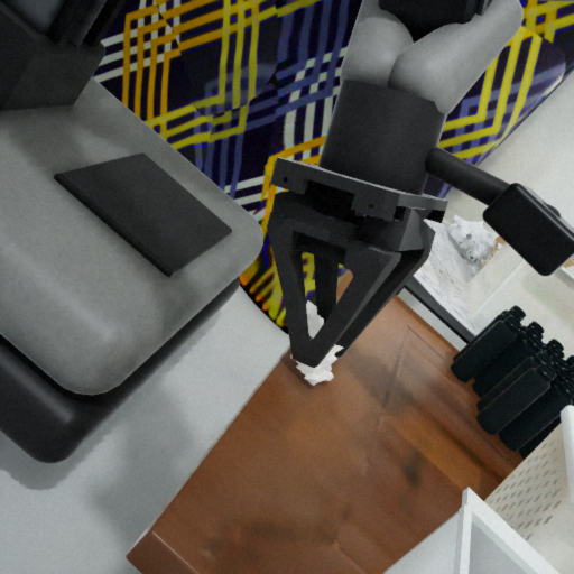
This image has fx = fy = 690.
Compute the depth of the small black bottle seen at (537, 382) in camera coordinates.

48.0 centimetres

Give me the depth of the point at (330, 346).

35.8 centimetres

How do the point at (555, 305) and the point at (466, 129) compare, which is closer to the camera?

The point at (555, 305)

